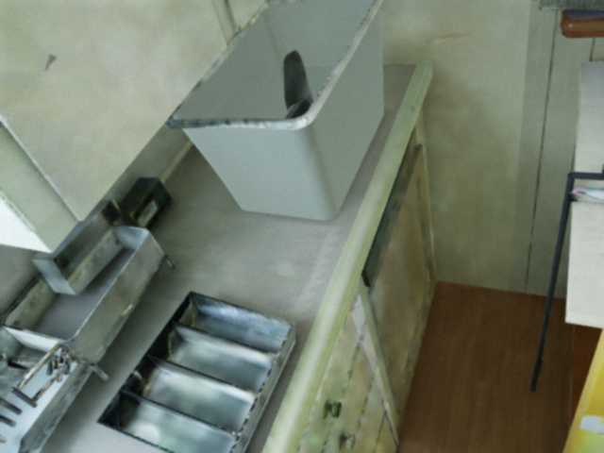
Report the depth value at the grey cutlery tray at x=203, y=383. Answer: ~31 in
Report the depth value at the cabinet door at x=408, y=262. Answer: ~55 in
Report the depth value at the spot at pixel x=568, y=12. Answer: ~37 in
